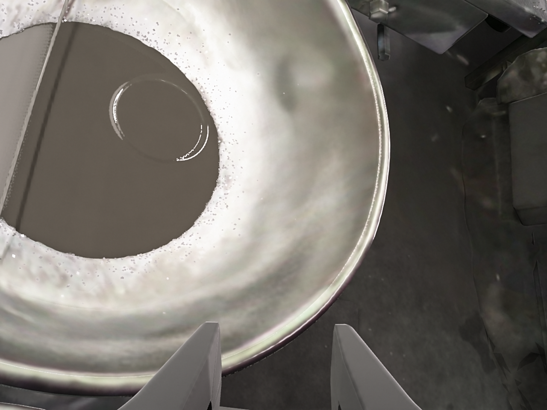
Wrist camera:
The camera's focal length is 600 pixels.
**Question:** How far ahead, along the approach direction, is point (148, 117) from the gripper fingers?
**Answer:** approximately 264 millimeters

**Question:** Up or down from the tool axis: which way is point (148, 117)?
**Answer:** down

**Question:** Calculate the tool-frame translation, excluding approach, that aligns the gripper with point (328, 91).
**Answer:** 28 millimeters to the right; 38 millimeters down

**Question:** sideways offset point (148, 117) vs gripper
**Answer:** 85 millimeters to the left

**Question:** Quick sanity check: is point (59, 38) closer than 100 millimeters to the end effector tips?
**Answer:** nope

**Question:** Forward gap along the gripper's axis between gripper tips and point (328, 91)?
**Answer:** approximately 277 millimeters

